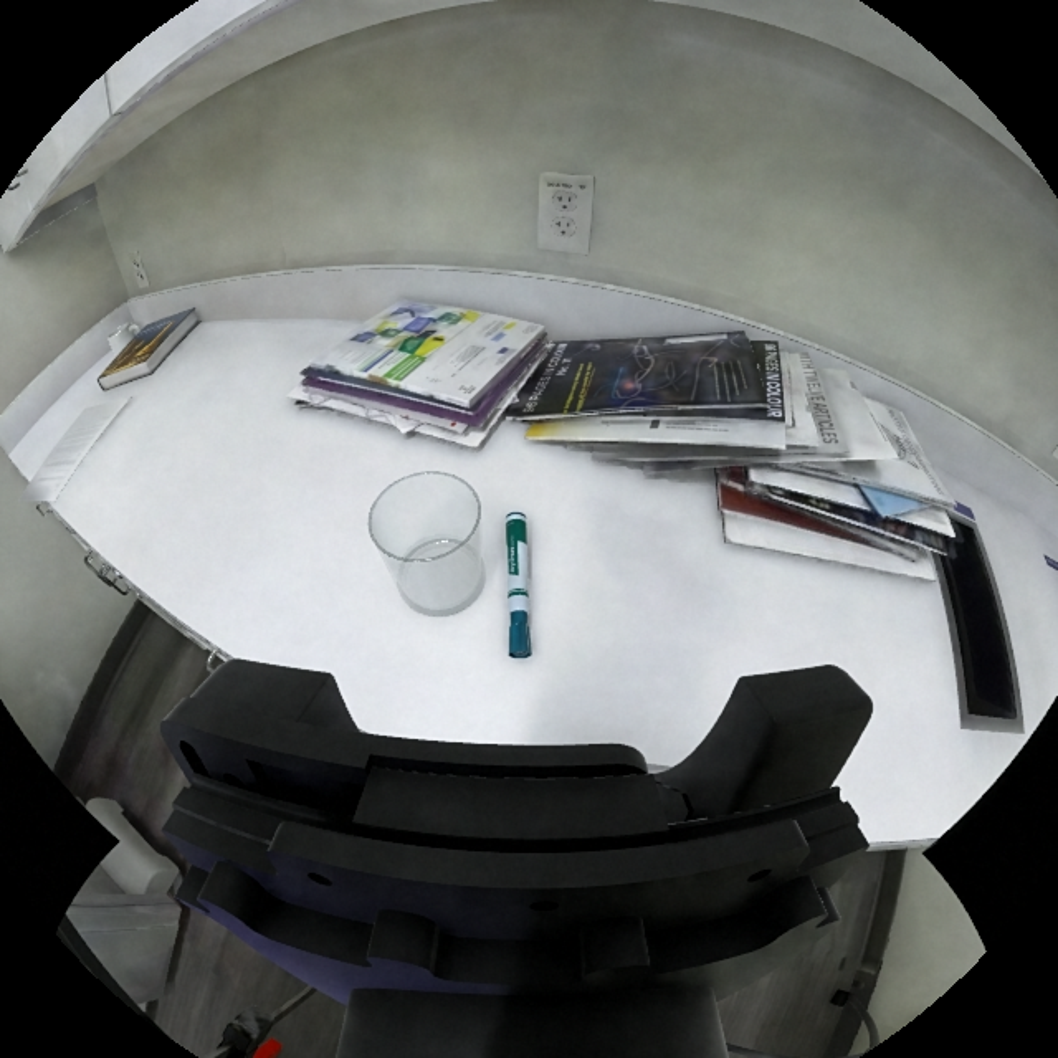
The real-world width of the clear glass cup is close to 74 millimetres.
End to end, the clear glass cup spans about 114 millimetres.
